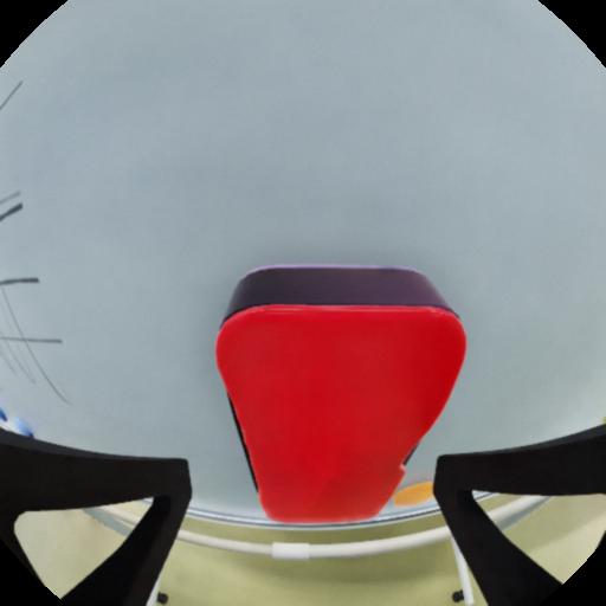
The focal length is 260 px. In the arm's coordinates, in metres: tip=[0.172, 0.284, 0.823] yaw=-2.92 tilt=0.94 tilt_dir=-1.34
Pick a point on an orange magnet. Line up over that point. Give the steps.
Orange magnet: pixel (413, 497)
Where the gripper would land: (305, 580)
Error right in the image ≈ 0.056 m
Error up in the image ≈ 0.014 m
Image right, in the arm's axes = (cos(yaw), sin(yaw)) = (cos(-2.92), sin(-2.92)) = (-0.976, -0.220)
Image up, in the arm's axes = (-sin(yaw), cos(yaw)) = (0.220, -0.976)
Move = error right × image right + error up × image up = 0.056 × (-0.976, -0.220) + 0.014 × (0.220, -0.976) = (-0.052, -0.026) m
Target = tip + move = (0.172, 0.284) + (-0.052, -0.026) = (0.120, 0.258) m
Distance to move = √((-0.052)² + (-0.026)²) = 0.058 m
Lined up to begin with (within 0.02 m)? 0.058 ≥ 0.02, so no
